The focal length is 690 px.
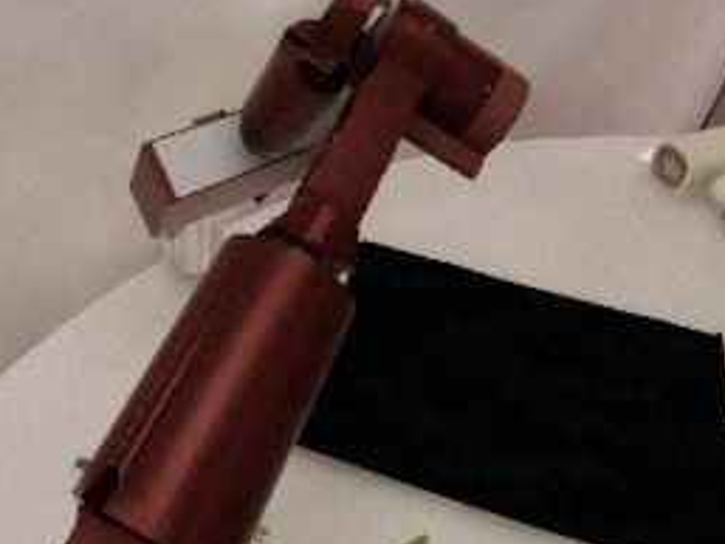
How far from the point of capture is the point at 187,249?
64.1 centimetres

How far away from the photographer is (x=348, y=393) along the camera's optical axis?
23.77 inches

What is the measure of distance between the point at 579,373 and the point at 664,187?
0.348m

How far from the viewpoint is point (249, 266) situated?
0.820 ft

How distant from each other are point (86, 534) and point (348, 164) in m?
0.163

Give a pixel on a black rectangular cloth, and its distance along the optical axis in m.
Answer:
(602,432), 0.622 m

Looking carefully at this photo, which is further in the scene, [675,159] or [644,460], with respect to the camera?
[675,159]

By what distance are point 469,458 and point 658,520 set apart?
140 millimetres

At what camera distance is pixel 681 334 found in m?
0.713

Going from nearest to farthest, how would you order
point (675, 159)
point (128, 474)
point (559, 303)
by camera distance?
point (128, 474) → point (559, 303) → point (675, 159)

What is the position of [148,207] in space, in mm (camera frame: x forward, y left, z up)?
(461, 150, 46)

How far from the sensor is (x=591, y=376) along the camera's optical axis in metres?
0.663

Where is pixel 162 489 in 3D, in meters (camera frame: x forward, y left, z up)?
(0.215, 0.062, -0.063)

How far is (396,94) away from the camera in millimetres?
306

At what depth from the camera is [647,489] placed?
59.5 cm

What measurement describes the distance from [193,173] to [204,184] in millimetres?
10

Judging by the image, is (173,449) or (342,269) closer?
(173,449)

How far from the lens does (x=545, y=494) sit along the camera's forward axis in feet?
1.887
